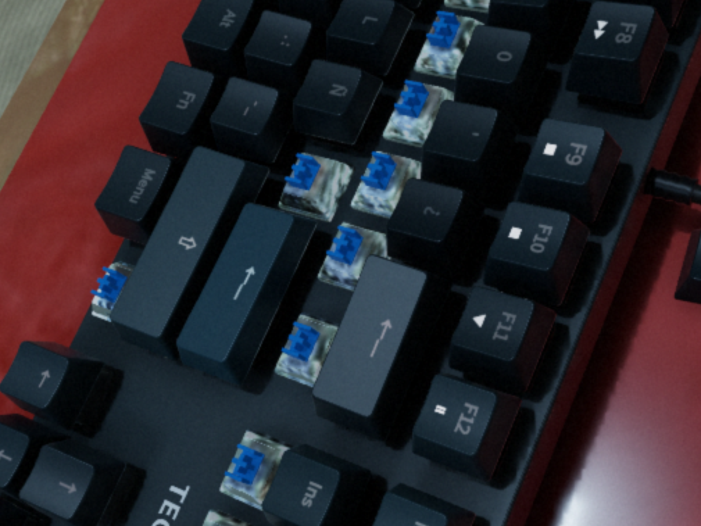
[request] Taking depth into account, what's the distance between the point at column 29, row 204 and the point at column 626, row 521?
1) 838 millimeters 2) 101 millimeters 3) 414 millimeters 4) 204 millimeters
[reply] 4
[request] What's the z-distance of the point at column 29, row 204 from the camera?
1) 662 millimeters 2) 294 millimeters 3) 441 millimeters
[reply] 2
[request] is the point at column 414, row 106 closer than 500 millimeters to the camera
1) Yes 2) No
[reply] 1
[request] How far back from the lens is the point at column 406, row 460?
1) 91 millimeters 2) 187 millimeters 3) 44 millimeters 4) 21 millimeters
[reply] 2
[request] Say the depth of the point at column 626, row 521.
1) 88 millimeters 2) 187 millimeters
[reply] 2
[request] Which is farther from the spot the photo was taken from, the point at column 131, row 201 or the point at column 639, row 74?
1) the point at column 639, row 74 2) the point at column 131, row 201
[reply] 2
